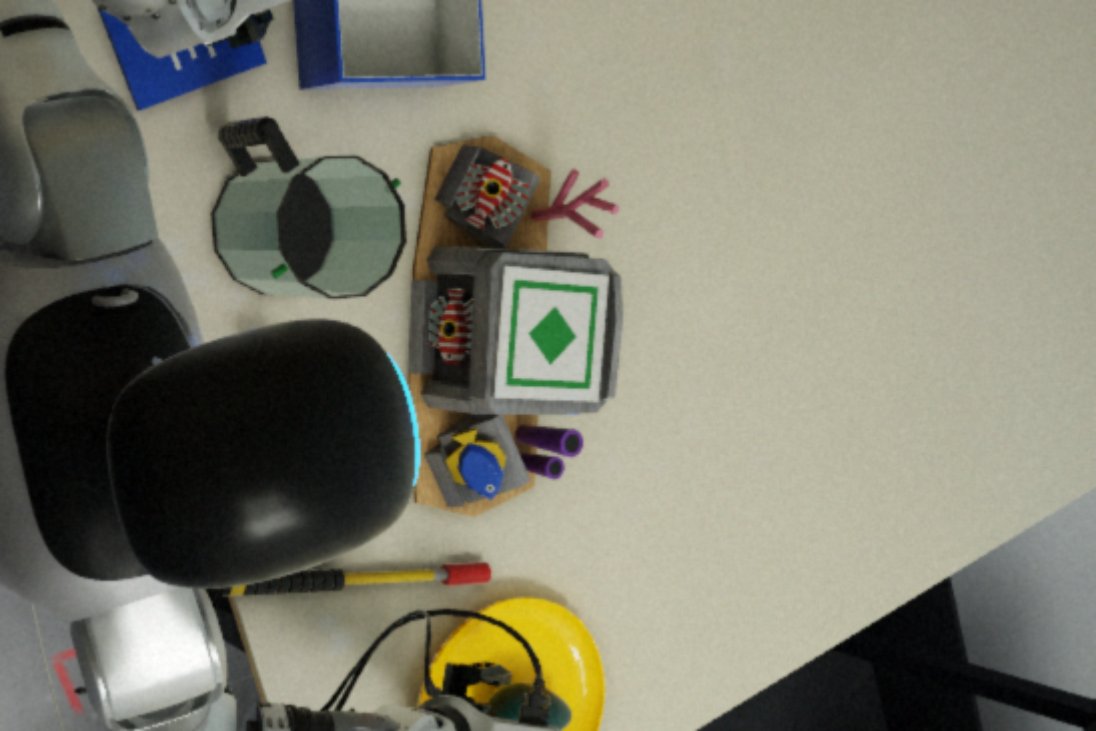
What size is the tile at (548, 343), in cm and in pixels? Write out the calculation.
Physical span ~ 10.4 cm
Endpoints: (544, 400), (554, 270)
Span in the image = sqrt((554 - 544)**2 + (400 - 270)**2) = 130 px
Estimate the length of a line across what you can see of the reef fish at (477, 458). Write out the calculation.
Physical span ~ 4.4 cm
Endpoints: (464, 484), (487, 440)
Span in the image = sqrt((487 - 464)**2 + (484 - 440)**2) = 50 px
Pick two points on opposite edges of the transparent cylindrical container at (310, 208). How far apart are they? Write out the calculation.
Physical span ~ 15.0 cm
Endpoints: (216, 201), (404, 216)
Span in the image = sqrt((404 - 216)**2 + (216 - 201)**2) = 189 px
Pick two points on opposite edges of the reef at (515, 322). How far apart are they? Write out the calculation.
Physical span ~ 30.0 cm
Endpoints: (508, 500), (523, 154)
Span in the image = sqrt((523 - 508)**2 + (500 - 154)**2) = 346 px
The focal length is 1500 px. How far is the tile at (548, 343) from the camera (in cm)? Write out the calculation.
Depth = focal length * physical span / span in the image = 1500 * 10.4 / 130 = 120.0 cm
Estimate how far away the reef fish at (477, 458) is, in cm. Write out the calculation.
Depth = focal length * physical span / span in the image = 1500 * 4.4 / 50 = 132.0 cm
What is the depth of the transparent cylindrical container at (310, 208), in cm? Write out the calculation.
Depth = focal length * physical span / span in the image = 1500 * 15.0 / 189 = 119.0 cm
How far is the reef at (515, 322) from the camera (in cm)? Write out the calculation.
Depth = focal length * physical span / span in the image = 1500 * 30.0 / 346 = 130.1 cm
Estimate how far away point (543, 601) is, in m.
1.338
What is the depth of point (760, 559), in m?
1.506
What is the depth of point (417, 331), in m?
1.253
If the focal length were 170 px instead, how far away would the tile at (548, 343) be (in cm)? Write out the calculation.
Depth = focal length * physical span / span in the image = 170 * 10.4 / 130 = 13.6 cm
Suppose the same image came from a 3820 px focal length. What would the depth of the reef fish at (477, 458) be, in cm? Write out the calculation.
Depth = focal length * physical span / span in the image = 3820 * 4.4 / 50 = 336.2 cm
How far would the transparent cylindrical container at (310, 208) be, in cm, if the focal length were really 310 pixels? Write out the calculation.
Depth = focal length * physical span / span in the image = 310 * 15.0 / 189 = 24.6 cm
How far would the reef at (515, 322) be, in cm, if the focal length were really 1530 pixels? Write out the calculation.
Depth = focal length * physical span / span in the image = 1530 * 30.0 / 346 = 132.7 cm
